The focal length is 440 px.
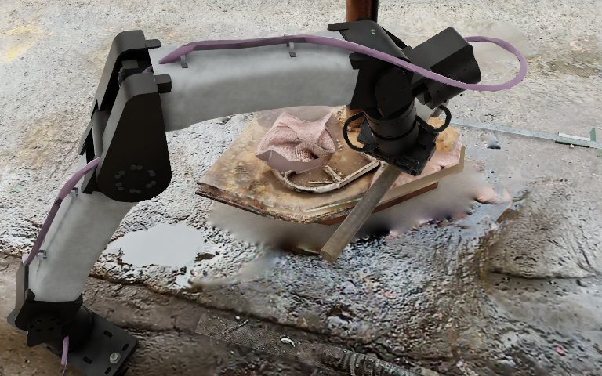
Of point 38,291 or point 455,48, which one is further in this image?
point 38,291

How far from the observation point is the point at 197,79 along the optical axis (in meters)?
0.363

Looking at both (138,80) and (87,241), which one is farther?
(87,241)

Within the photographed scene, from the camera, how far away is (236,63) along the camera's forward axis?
1.244 ft

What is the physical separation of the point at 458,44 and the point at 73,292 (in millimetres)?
509

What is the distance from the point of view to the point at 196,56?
1.234ft

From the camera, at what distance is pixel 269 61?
1.269 feet

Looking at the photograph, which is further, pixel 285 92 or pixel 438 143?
pixel 438 143

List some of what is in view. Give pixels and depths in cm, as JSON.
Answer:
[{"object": "silver vernier caliper", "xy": [590, 143], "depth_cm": 78.5}, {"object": "rusty brown hammer", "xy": [366, 210], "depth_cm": 59.6}, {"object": "dark wrapped pipe", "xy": [345, 364], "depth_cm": 59.0}, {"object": "pink cloth rag", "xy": [296, 147], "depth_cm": 66.5}]

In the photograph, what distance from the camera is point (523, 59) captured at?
424mm

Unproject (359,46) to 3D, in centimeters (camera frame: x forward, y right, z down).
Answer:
(40.0, 5.3, -12.7)

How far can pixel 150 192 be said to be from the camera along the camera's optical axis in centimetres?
41.3

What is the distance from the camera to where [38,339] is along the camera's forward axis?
0.543 meters

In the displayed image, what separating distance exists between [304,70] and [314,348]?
390mm

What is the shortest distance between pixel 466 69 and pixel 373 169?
0.757ft

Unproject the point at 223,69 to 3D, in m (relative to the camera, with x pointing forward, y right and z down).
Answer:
(0.372, -0.065, -0.100)

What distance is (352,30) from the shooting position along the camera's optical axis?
0.433 m

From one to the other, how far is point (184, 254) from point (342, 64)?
0.445 meters
